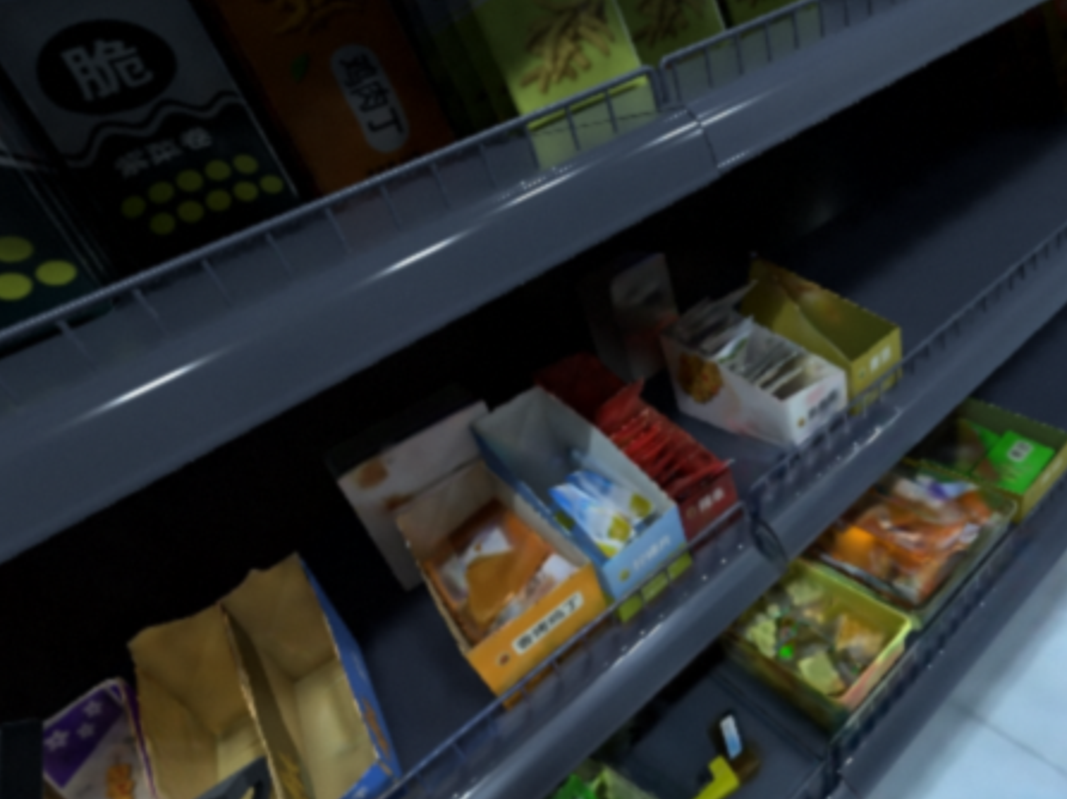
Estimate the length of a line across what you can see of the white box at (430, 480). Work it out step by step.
Real size ≈ 13.4 cm
Edge pixels: (363, 523), (480, 450)
Size in the image = sqrt((480 - 363)^2 + (523 - 450)^2) = 138 px
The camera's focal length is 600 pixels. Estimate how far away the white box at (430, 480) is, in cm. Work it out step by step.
Distance from the camera = focal length * real size / size in the image = 600 * 13.4 / 138 = 58.3 cm
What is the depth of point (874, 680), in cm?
75.8
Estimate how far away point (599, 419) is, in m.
0.585
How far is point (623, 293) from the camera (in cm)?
78.4
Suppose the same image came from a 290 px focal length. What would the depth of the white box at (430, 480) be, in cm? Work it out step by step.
Distance from the camera = focal length * real size / size in the image = 290 * 13.4 / 138 = 28.2 cm
